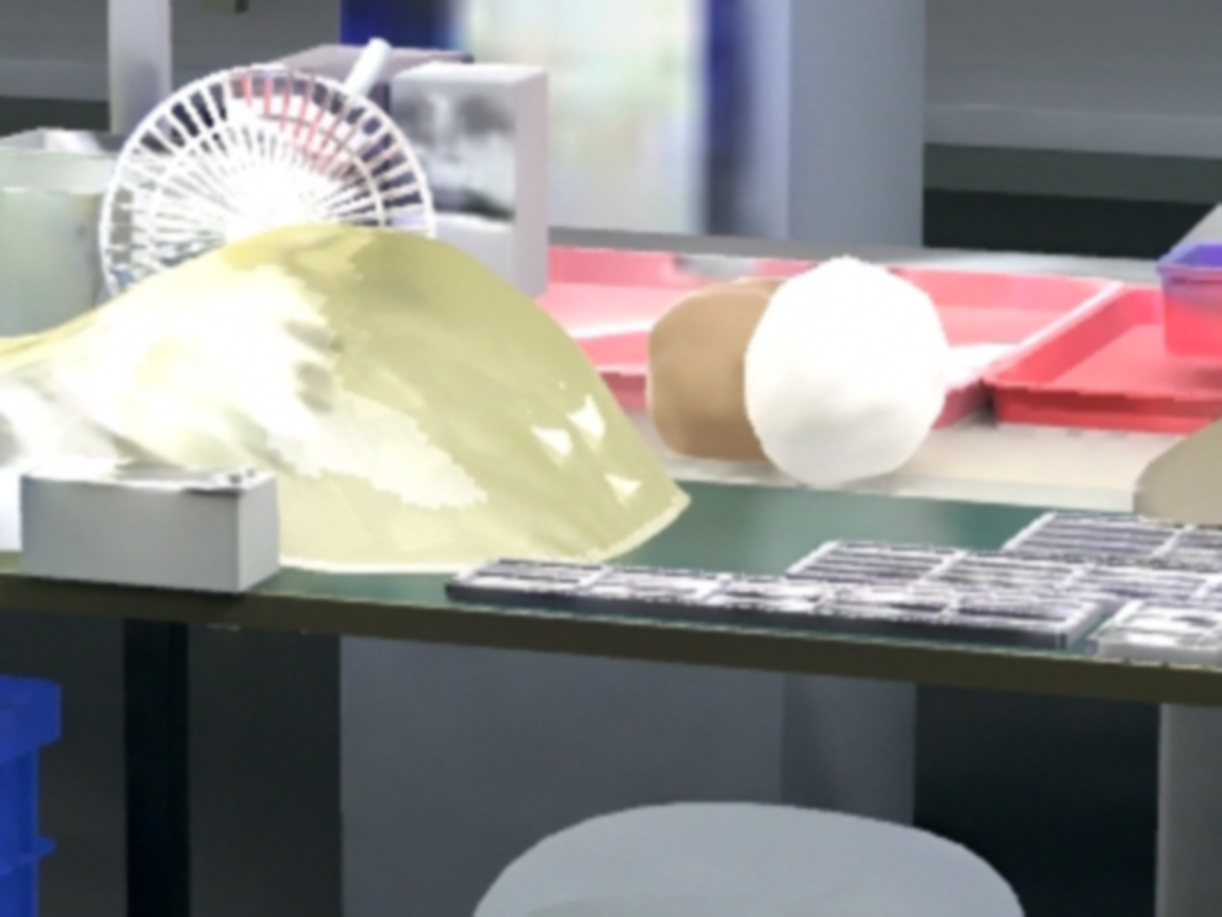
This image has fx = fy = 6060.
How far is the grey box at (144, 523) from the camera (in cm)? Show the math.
Physical span ≈ 16.2 cm
Endpoints: (19, 517), (279, 530)
Span in the image = √((279 − 19)² + (530 − 517)²) = 260 px
Depth = focal length × physical span / span in the image = 6060 × 16.2 / 260 = 377.6 cm
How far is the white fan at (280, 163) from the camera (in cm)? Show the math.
Physical span ≈ 21.6 cm
Endpoints: (101, 201), (407, 137)
Span in the image = √((407 − 101)² + (201 − 137)²) = 313 px
Depth = focal length × physical span / span in the image = 6060 × 21.6 / 313 = 418.2 cm
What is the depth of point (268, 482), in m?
3.743
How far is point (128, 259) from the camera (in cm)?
432.7
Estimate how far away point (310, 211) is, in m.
4.163
